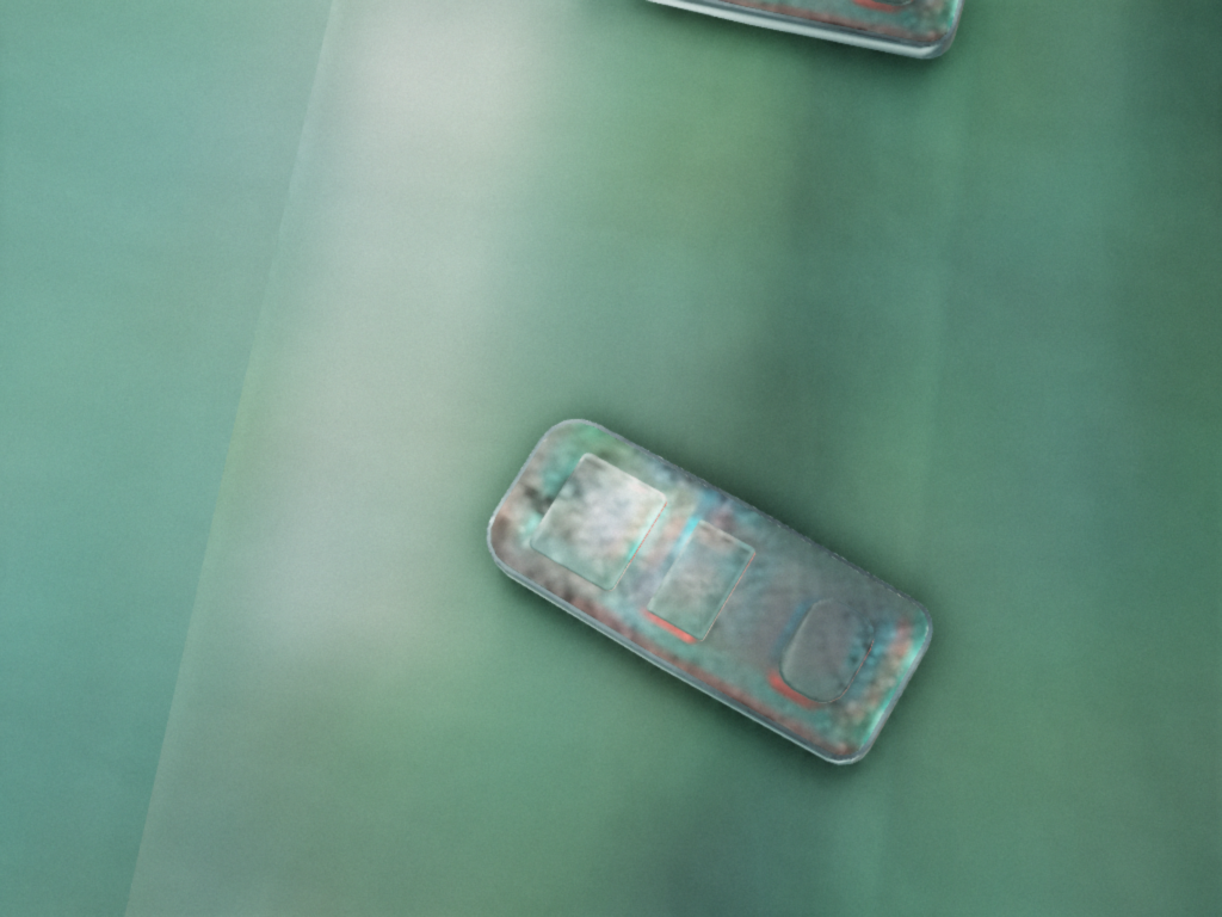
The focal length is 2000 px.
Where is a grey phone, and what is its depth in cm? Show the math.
Location: (613, 514)
Endpoints: (515, 477), (899, 697)
Size in pixels = sqrt((899 - 515)**2 + (697 - 477)**2) = 443 px
Physical size ~ 11.6 cm
Depth = focal length * physical size / size in pixels = 2000 * 11.6 / 443 = 52.4 cm
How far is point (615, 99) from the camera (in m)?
0.577
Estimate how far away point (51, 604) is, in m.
0.560
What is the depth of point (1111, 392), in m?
0.536
